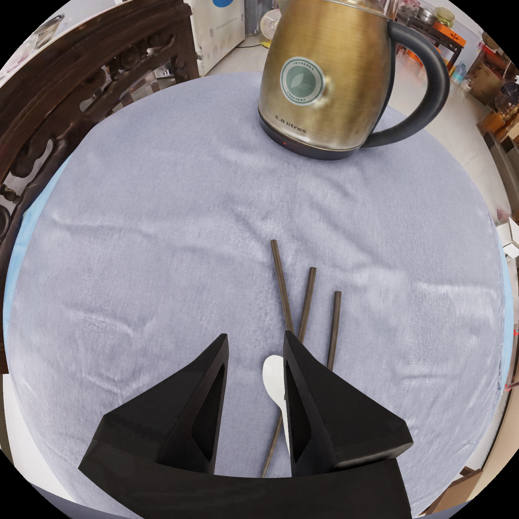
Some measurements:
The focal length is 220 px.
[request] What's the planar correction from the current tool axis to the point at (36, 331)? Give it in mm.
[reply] 305 mm to the left; 80 mm down
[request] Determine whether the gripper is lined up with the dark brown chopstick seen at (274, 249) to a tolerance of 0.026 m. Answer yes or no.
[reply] Yes
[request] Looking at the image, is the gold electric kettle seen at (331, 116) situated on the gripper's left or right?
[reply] Right
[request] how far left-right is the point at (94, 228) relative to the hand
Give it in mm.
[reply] 209 mm to the left
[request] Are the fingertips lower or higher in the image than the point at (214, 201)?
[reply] Lower
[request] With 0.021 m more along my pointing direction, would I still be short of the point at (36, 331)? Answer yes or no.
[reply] Yes
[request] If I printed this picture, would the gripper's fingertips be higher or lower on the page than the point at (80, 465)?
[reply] Higher
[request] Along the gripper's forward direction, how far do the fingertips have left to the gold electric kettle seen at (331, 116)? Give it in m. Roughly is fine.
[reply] 0.15 m
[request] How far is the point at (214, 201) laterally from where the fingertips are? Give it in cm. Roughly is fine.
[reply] 5 cm to the left
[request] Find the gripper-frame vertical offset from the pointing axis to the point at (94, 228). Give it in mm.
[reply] 30 mm up
